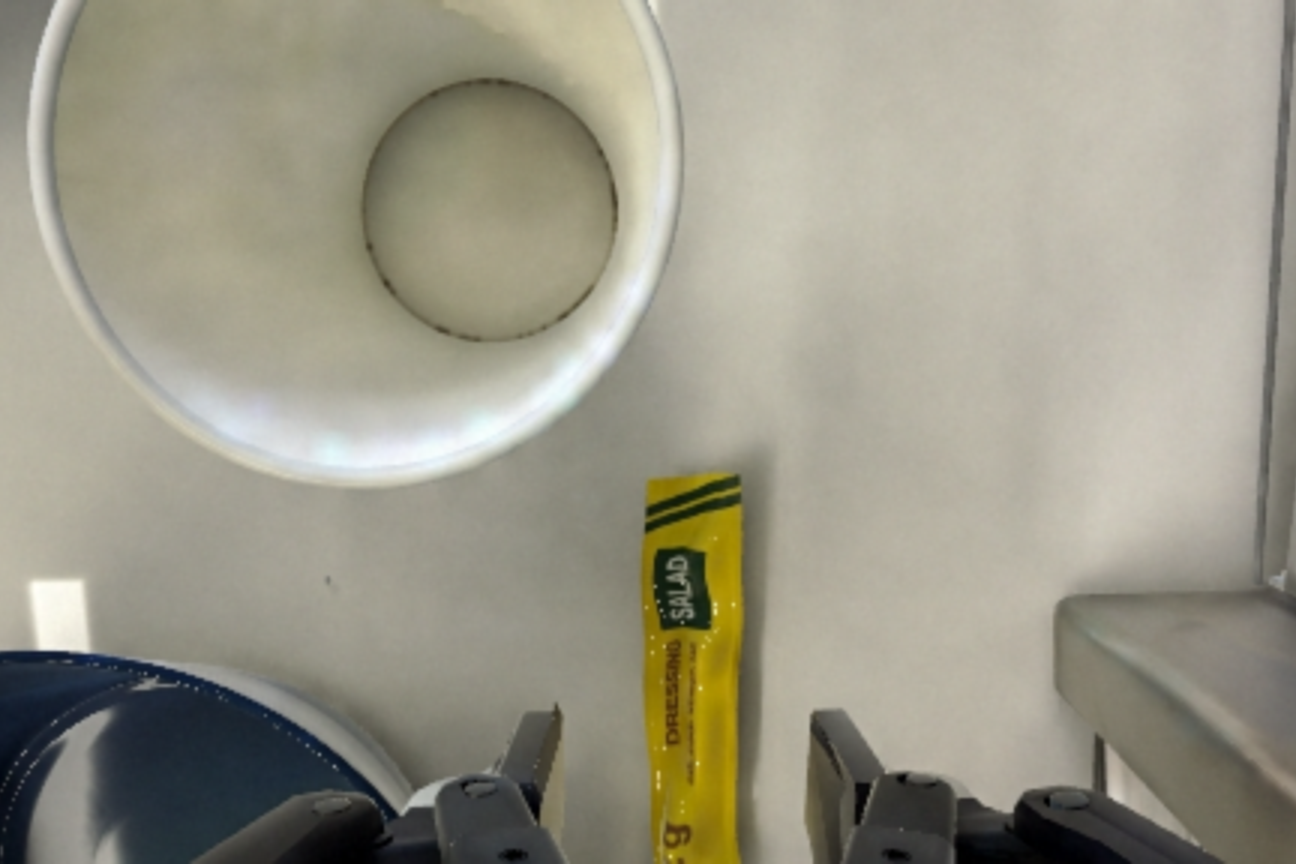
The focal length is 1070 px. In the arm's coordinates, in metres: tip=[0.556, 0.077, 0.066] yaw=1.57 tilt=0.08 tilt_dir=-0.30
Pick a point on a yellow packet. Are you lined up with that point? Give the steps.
Yellow packet: pixel (682, 559)
Spot straight below the gripper: (685, 632)
Offset right in the picture ≈ -0.001 m
Offset up in the picture ≈ 0.019 m
Picture right, in the arm's axes = (cos(yaw), sin(yaw)) = (cos(1.57), sin(1.57)) = (0.001, 1.000)
Picture up, in the arm's axes = (-sin(yaw), cos(yaw)) = (-1.000, 0.001)
Move = offset right × picture right + offset up × picture up = -0.001 × (0.001, 1.000) + 0.019 × (-1.000, 0.001) = (-0.019, -0.001) m
Target = tip + move = (0.556, 0.077) + (-0.019, -0.001) = (0.537, 0.076) m
Length of the move = √((-0.019)² + (-0.001)²) = 0.019 m
Lined up (within 0.02 m)? 0.019 < 0.02, so yes
